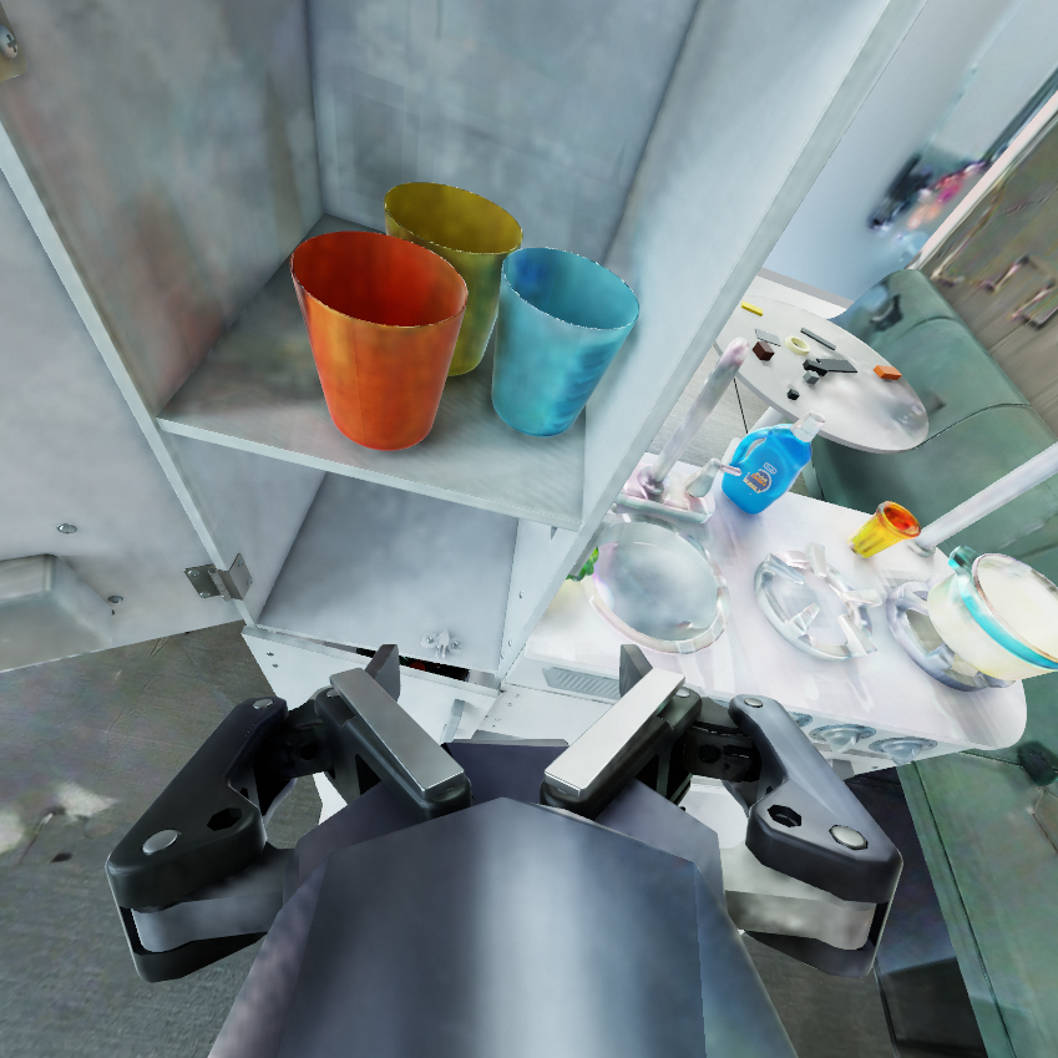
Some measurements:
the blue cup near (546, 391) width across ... 0.07 m.
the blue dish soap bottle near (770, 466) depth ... 0.51 m.
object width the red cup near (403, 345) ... 0.07 m.
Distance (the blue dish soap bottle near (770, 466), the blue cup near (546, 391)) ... 0.36 m.
